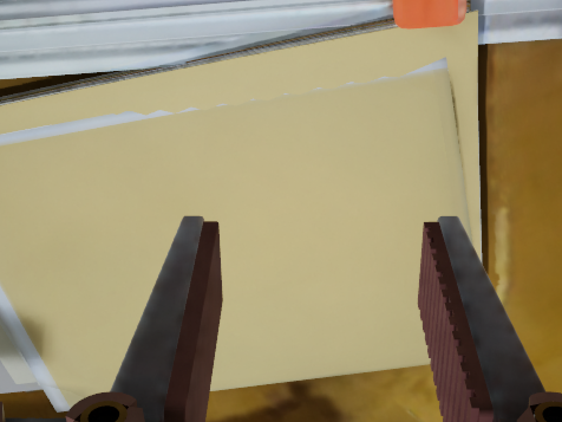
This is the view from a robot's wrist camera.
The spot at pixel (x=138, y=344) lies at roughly 5.3 inches from the camera.
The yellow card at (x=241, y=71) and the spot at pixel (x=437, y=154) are 3.2 inches apart.
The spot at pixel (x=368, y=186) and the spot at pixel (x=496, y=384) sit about 8.7 inches from each other.
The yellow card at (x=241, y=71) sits 12.4 inches from the camera.
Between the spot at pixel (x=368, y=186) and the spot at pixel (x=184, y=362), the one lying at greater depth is the spot at pixel (x=368, y=186).
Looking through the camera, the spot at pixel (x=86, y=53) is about 12.7 inches away.
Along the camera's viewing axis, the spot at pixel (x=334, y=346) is 15.5 inches out.
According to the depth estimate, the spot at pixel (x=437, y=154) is 13.0 inches from the camera.
